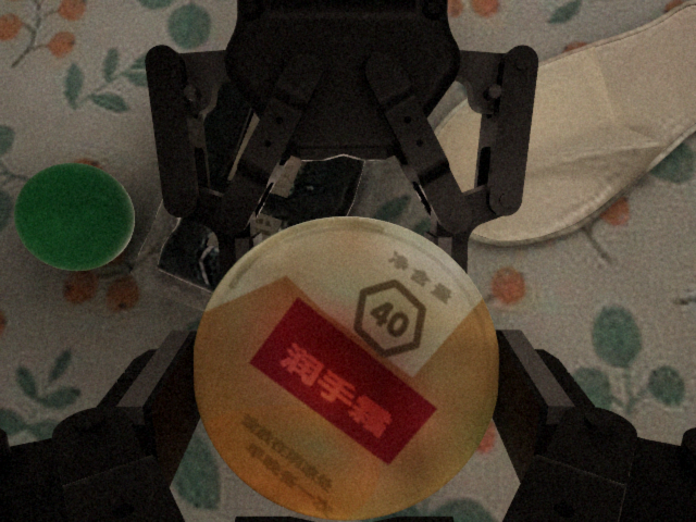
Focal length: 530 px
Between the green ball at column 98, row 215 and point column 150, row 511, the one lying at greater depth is the green ball at column 98, row 215.
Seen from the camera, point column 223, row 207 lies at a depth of 7.6 inches.
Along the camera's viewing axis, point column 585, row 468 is 3.3 inches out.
